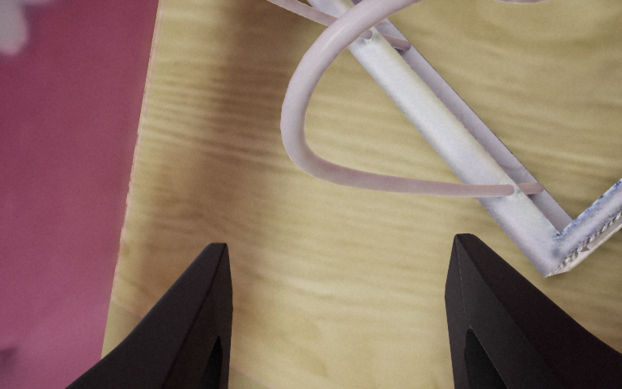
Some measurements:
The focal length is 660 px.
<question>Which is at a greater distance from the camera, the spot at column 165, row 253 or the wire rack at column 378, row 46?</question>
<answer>the spot at column 165, row 253</answer>
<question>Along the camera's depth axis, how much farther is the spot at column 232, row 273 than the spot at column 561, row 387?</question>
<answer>327 mm</answer>
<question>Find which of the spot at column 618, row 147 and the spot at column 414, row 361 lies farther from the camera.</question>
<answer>the spot at column 414, row 361</answer>
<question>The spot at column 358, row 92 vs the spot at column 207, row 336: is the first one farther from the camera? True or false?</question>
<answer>true</answer>
